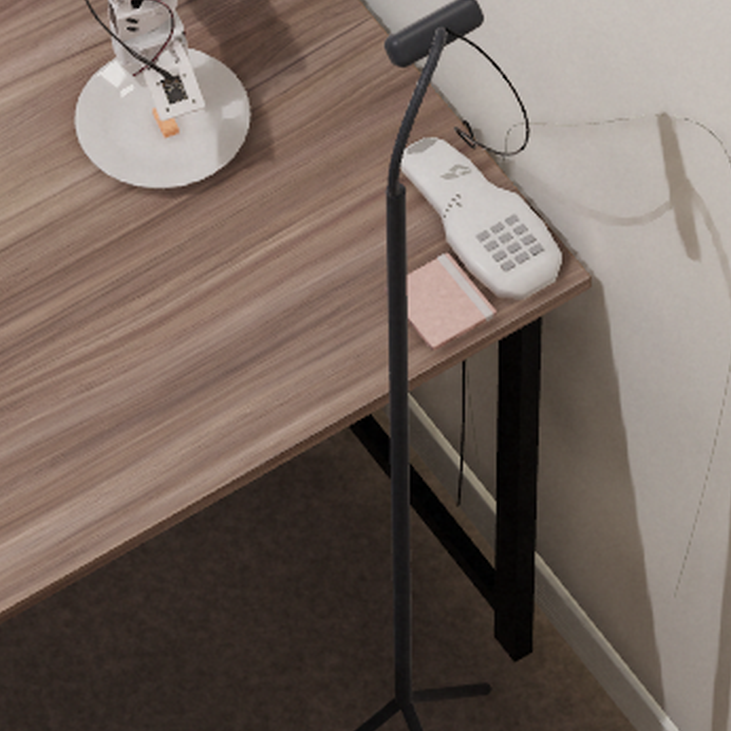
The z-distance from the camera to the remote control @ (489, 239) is 4.77 metres.
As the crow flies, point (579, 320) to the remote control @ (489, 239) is 0.17 metres.
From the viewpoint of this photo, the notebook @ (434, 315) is 4.74 metres away.
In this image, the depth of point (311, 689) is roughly 5.37 metres.
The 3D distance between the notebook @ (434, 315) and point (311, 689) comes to 0.76 metres.
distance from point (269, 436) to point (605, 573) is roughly 0.65 metres
